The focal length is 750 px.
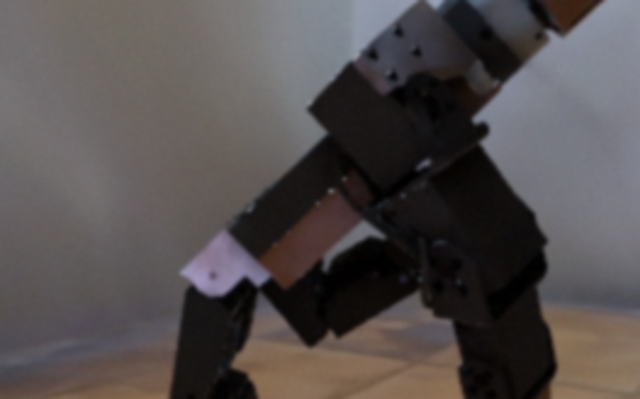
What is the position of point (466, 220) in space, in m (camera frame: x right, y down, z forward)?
(0.047, 0.007, 0.242)

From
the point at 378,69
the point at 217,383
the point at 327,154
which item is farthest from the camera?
the point at 217,383

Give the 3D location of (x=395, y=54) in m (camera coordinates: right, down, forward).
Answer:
(0.024, -0.046, 0.246)

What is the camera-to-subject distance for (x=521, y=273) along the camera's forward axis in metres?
0.271

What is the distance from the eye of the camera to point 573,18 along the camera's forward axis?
0.313m

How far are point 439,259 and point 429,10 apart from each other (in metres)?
0.088

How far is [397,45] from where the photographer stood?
24.8 cm

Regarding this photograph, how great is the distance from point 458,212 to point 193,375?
0.482 ft

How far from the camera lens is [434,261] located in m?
0.245

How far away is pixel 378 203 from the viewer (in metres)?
0.267

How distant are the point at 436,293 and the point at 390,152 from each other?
5.0 cm

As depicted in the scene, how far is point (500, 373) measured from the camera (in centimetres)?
25.4

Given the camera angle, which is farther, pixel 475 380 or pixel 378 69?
pixel 475 380

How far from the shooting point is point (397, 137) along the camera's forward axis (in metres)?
0.248

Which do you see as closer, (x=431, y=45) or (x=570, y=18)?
(x=431, y=45)

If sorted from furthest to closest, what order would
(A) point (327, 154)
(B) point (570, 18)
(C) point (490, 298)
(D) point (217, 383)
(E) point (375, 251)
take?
(E) point (375, 251), (D) point (217, 383), (B) point (570, 18), (A) point (327, 154), (C) point (490, 298)

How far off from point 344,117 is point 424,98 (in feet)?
0.092

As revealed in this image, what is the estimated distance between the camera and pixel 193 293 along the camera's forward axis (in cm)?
31.5

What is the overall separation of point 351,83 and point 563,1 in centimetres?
11.4

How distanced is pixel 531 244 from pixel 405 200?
0.046 m

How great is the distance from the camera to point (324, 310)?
0.387 metres

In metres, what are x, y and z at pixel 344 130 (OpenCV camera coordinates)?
(0.009, -0.023, 0.260)

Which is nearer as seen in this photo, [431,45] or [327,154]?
[431,45]
